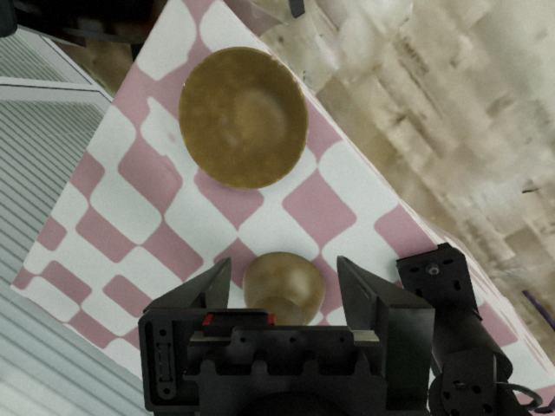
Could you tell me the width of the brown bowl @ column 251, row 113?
My estimate is 0.119 meters.
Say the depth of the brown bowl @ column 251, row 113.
Roughly 0.253 meters.
